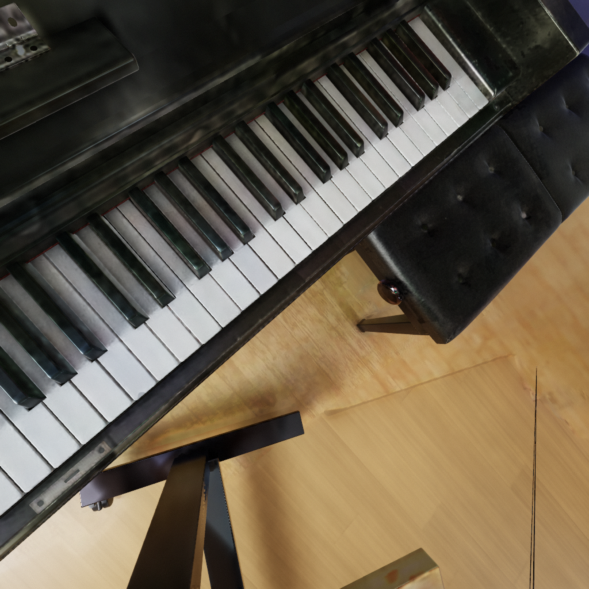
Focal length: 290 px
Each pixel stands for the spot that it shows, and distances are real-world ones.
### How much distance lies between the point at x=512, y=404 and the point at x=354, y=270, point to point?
0.916m.

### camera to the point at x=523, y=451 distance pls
1.234m.

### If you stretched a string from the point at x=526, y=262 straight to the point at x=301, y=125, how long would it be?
0.713m.

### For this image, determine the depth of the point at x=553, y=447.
1.275m.

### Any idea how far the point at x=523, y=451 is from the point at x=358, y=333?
0.906m.

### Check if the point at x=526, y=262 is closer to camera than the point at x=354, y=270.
Yes.

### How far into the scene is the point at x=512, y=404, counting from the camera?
1.248m.

